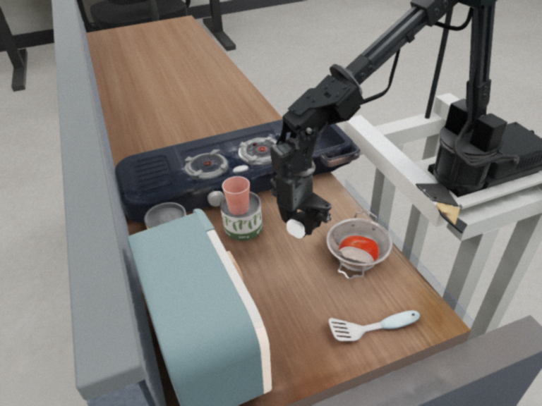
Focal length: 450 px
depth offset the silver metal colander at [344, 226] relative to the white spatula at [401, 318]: 11 centimetres
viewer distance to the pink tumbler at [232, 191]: 72 centimetres
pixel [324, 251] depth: 71 centimetres
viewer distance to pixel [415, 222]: 128 centimetres
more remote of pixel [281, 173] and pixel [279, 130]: pixel [279, 130]
